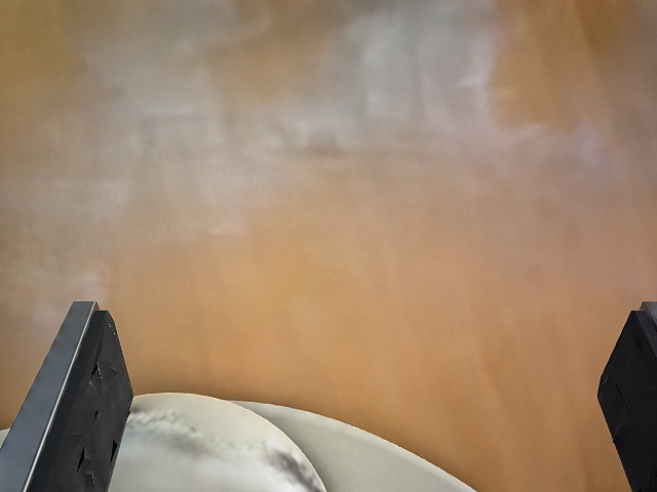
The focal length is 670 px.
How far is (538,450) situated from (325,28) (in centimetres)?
14.5

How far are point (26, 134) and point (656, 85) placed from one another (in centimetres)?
19.9

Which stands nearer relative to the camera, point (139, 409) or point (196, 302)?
point (139, 409)

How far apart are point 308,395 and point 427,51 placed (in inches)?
4.46

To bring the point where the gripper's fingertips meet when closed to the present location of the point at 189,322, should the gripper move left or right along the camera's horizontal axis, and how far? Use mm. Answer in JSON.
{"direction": "left", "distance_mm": 49}

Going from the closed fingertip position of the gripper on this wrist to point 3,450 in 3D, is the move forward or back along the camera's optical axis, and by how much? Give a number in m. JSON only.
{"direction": "back", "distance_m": 0.030}

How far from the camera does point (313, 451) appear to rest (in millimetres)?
195

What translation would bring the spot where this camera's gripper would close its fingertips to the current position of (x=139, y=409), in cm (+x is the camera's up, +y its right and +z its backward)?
(-2.3, -5.6, -5.4)

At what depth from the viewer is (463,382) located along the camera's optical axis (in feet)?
0.658

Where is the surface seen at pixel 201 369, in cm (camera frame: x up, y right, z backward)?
(-3.7, -3.8, -20.3)

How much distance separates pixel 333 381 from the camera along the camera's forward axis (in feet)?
0.660

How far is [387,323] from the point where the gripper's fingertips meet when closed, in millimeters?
82

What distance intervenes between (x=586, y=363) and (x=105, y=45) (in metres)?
0.179

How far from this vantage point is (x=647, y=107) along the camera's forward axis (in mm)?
210

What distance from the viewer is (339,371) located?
202 millimetres

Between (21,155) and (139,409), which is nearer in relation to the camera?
(139,409)

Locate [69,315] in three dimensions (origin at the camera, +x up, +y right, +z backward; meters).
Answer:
(-0.011, -0.043, -0.111)

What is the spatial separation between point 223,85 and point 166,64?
2.0cm

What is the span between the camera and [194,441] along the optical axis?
168 mm

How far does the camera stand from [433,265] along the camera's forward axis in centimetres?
20.5

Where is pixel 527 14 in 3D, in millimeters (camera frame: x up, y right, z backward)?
(74, 63, -215)

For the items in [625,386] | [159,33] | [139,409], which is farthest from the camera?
[159,33]

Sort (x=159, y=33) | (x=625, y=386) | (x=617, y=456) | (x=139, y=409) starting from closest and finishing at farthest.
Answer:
(x=625, y=386) → (x=139, y=409) → (x=617, y=456) → (x=159, y=33)

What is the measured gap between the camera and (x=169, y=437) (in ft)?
0.553

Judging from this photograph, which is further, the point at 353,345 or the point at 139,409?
the point at 353,345

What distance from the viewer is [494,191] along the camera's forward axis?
0.208 metres

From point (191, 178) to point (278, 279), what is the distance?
0.137 ft
